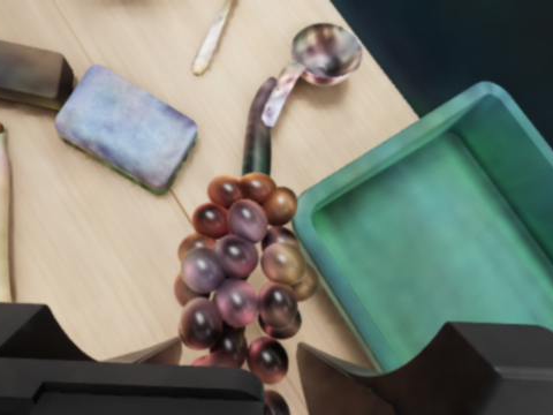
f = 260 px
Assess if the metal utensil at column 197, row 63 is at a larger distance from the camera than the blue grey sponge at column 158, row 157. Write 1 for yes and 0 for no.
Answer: 1
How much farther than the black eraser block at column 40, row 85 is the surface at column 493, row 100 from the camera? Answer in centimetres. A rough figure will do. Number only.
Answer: 11
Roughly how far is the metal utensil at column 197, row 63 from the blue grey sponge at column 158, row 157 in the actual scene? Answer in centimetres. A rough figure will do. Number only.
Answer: 12
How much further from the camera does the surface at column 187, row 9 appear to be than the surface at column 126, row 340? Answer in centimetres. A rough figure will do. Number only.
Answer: 8
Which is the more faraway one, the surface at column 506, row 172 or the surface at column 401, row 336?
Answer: surface at column 506, row 172
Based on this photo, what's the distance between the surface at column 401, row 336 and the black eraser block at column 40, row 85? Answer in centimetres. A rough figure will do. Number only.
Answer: 40
